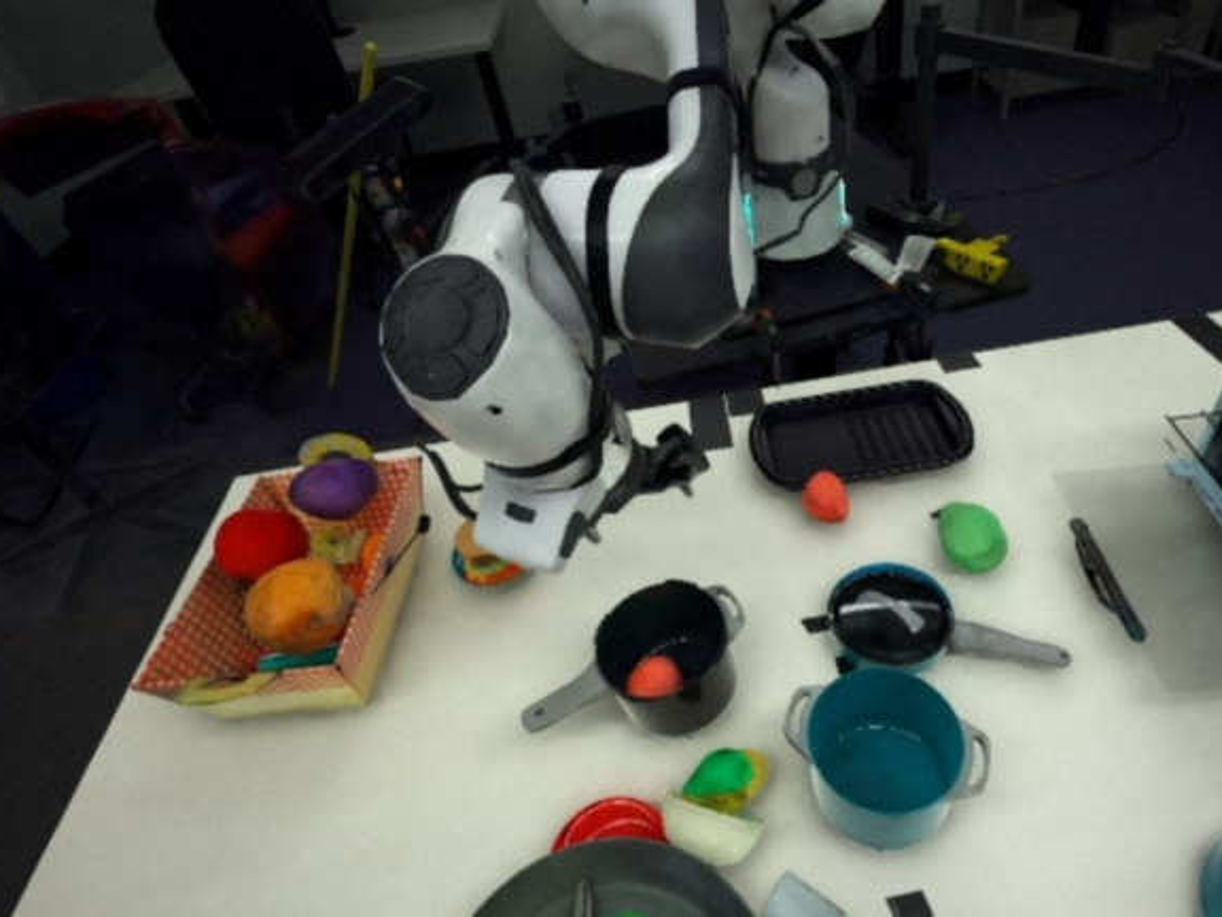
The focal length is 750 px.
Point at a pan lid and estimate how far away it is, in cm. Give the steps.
Location: (879, 635)
Opposite edges: (827, 618), (954, 618)
Size in pixels = 954 - 827 = 127 px
Physical size ≈ 11.3 cm
Depth = focal length × physical size / size in pixels = 750 × 11.3 / 127 = 66.7 cm
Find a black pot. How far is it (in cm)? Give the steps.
Location: (711, 629)
Opposite edges: (632, 721), (634, 592)
Size in pixels = √((634 - 632)² + (721 - 592)²) = 129 px
Physical size ≈ 10.9 cm
Depth = focal length × physical size / size in pixels = 750 × 10.9 / 129 = 63.4 cm
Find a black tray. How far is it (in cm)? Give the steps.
Location: (839, 436)
Opposite edges: (751, 452), (969, 416)
Size in pixels = √((969 - 751)² + (452 - 416)²) = 221 px
Physical size ≈ 25.8 cm
Depth = focal length × physical size / size in pixels = 750 × 25.8 / 221 = 87.6 cm
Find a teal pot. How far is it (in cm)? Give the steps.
Location: (881, 756)
Opposite edges: (818, 800), (943, 696)
Size in pixels = √((943 - 818)² + (800 - 696)²) = 163 px
Physical size ≈ 12.3 cm
Depth = focal length × physical size / size in pixels = 750 × 12.3 / 163 = 56.6 cm
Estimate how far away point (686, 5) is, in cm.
45.1
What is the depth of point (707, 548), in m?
0.807
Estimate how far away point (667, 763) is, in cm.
63.7
